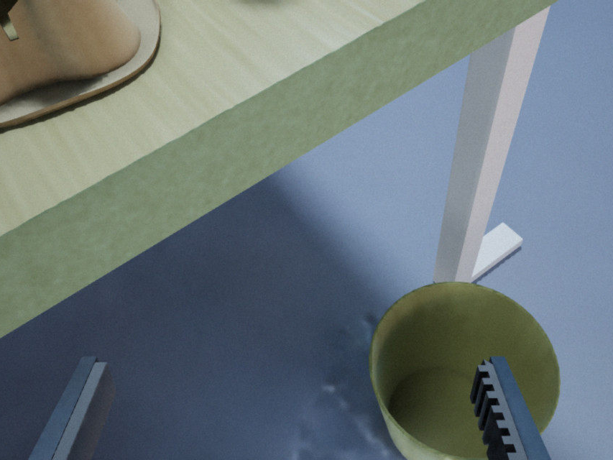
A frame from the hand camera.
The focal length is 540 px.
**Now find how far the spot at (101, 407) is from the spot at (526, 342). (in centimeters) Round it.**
roughly 65cm

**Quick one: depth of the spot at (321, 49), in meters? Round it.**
roughly 0.21m

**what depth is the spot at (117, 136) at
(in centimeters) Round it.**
roughly 20cm

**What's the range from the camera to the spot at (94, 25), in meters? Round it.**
roughly 0.21m

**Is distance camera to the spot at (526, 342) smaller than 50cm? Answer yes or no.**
no

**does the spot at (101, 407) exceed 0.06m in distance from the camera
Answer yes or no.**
yes

